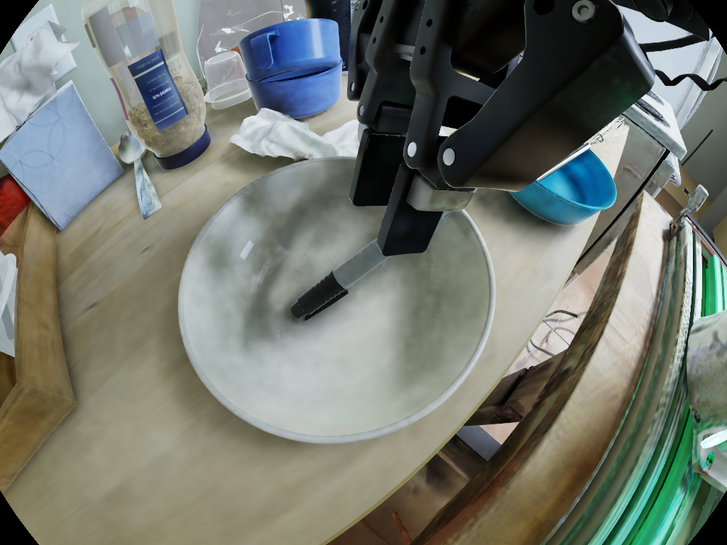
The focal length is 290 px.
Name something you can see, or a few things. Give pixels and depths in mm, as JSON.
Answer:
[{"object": "little tub", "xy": [221, 89], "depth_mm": 284}, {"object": "tall clear plastic jar", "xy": [171, 114], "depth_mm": 190}, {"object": "tissue box", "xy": [52, 177], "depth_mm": 172}, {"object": "grey marker", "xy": [306, 304], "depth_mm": 146}, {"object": "spoon", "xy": [149, 207], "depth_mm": 214}, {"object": "blue cup", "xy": [277, 50], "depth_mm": 203}]

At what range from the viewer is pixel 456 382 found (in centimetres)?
9.5

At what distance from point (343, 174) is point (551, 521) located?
285mm

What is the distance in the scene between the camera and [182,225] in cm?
20.4

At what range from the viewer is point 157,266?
0.184m

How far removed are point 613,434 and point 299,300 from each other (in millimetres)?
270

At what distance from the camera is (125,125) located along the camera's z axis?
0.300m

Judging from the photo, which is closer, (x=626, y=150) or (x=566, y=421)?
(x=566, y=421)

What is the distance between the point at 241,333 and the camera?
0.137 meters

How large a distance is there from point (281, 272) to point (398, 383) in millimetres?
91

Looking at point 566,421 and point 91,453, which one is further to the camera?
point 566,421

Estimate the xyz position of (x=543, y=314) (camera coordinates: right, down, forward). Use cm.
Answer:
(11.6, 2.7, 16.3)

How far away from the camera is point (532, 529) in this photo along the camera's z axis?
0.413 ft

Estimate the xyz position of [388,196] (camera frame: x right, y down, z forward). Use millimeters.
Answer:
(12, -37, 137)

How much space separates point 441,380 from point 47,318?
0.298 meters

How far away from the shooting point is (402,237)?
10.9 centimetres

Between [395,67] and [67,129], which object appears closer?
[395,67]

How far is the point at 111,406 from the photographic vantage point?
0.422 feet
